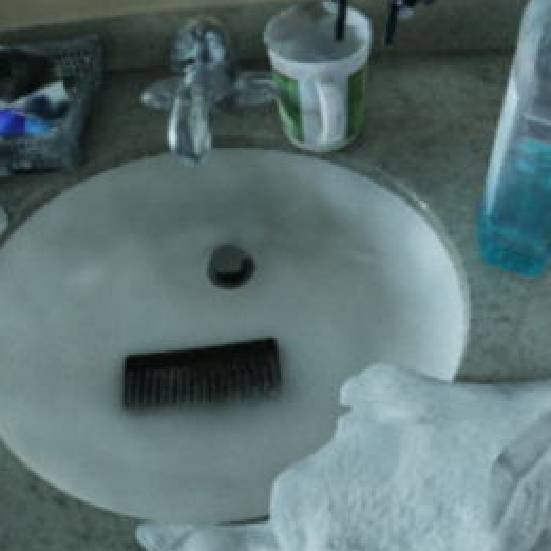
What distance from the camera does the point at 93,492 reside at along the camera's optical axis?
0.409m

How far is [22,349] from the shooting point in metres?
0.505

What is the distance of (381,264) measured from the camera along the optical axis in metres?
0.544

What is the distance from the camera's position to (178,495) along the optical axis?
430mm

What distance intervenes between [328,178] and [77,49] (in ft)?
1.016

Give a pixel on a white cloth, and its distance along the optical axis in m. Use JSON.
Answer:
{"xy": [461, 509], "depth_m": 0.257}

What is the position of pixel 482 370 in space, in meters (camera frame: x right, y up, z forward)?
(0.141, -0.071, 0.367)

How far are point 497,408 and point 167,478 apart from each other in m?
0.276

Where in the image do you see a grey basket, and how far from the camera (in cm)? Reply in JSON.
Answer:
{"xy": [87, 98], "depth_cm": 52.5}

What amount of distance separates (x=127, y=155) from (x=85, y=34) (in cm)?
15.8

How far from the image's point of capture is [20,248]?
515 millimetres

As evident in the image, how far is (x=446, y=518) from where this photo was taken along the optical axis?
26.1cm

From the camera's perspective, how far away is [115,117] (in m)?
0.545

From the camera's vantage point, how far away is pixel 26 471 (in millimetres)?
363

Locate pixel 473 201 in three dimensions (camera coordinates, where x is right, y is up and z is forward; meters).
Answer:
(0.167, 0.059, 0.442)
